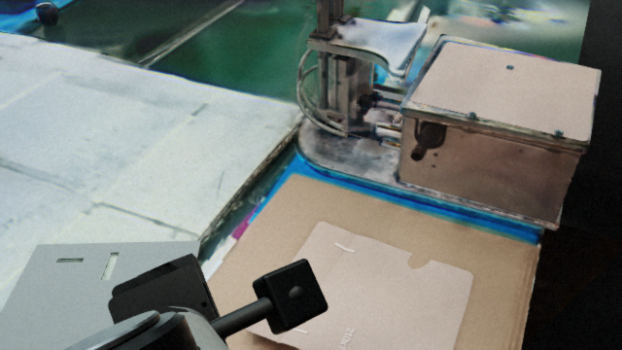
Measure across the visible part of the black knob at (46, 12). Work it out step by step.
Real span ~ 5.8 cm
Edges: (46, 3), (46, 28)
Span in pixels = 28 - 3 = 25 px
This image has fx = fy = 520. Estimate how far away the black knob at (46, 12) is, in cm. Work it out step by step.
Distance from the camera = focal length * real span / span in pixels = 520 * 5.8 / 25 = 120.6 cm
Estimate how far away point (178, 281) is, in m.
0.371
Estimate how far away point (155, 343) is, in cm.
18.9
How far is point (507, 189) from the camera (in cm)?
66.5
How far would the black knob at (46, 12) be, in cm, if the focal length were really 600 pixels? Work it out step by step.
Distance from the camera = focal length * real span / span in pixels = 600 * 5.8 / 25 = 139.2 cm
